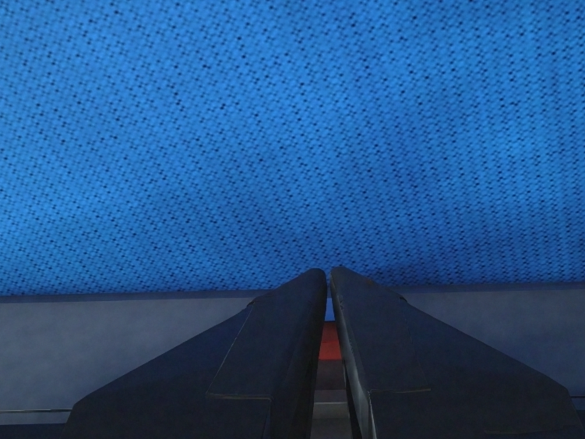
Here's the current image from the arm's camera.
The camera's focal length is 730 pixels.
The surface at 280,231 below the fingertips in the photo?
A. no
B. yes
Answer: A. no
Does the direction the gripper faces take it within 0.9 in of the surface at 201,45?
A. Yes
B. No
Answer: B. No
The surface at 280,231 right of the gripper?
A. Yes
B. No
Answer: B. No
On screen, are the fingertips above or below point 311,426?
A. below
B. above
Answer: B. above
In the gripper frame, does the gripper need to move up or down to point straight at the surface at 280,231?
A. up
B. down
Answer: B. down
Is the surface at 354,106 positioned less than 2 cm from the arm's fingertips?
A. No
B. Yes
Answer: A. No
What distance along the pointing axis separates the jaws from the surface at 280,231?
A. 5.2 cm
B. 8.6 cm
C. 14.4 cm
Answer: A. 5.2 cm
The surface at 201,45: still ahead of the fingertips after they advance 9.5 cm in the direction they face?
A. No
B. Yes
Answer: A. No
